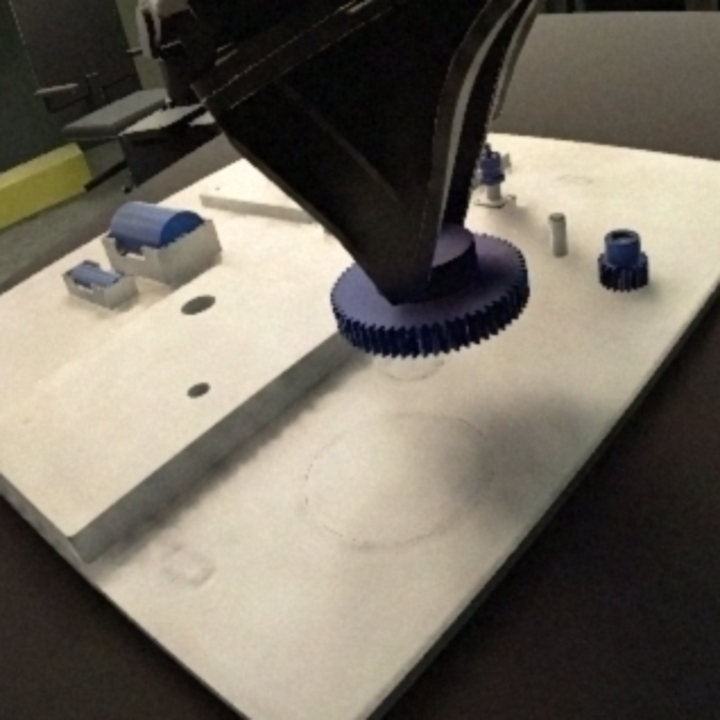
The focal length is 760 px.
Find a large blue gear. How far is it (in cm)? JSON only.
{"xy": [458, 288], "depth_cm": 22.2}
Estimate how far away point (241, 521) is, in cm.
23.8
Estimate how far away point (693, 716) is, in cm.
16.3
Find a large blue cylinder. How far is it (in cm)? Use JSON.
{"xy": [136, 234], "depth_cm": 40.3}
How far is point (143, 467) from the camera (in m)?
0.248
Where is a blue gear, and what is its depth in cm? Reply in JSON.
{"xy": [630, 266], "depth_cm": 30.0}
